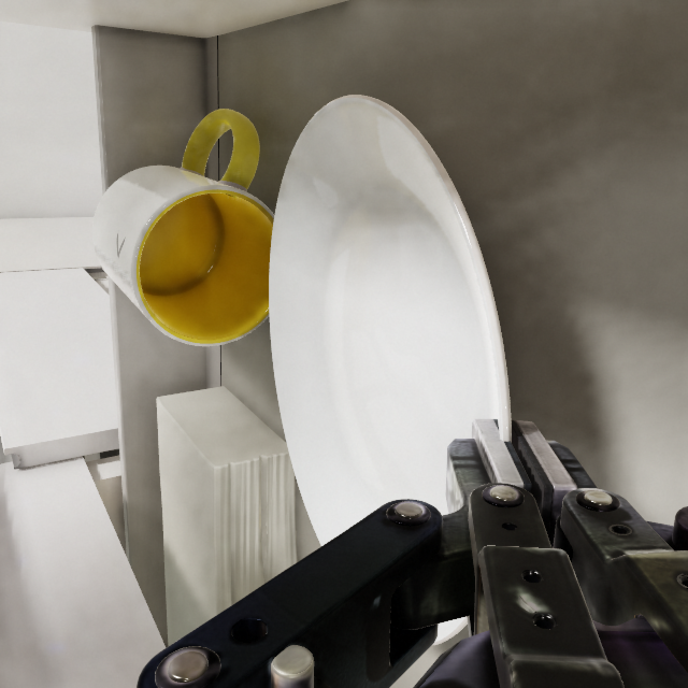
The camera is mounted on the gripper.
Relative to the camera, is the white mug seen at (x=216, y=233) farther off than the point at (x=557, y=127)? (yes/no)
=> yes
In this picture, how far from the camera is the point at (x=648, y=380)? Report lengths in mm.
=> 167 mm
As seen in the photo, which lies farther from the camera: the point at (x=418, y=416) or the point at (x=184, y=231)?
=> the point at (x=184, y=231)
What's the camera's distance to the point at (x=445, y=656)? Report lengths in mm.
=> 83 mm
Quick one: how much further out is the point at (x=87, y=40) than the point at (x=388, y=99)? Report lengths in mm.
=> 1220 mm
